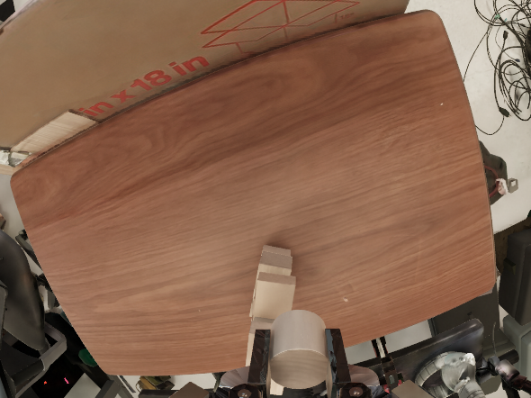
Which way is the crumpled tape wad @ <5, 157> from the fingertips, left or right, and how far, in cm? Return JSON. Use signs: + is right.
Answer:
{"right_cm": -37.5}
How far should I advance the hand so its fingertips are level with the crumpled tape wad @ <5, 157>, in cm? Return JSON.
Answer:
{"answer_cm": 15.1}
